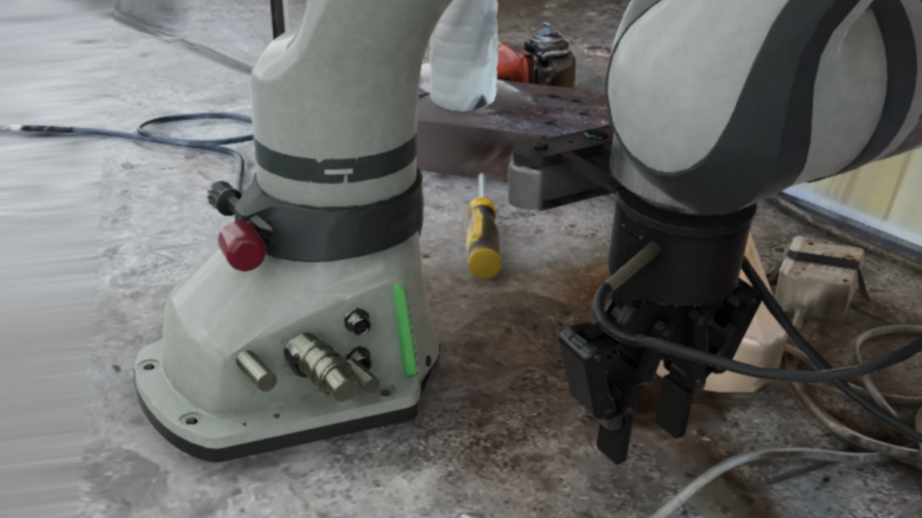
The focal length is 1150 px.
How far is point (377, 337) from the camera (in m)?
0.795
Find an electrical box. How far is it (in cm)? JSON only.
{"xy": [830, 281], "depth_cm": 93.6}
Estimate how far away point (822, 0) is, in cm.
40.0
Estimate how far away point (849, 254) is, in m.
0.978
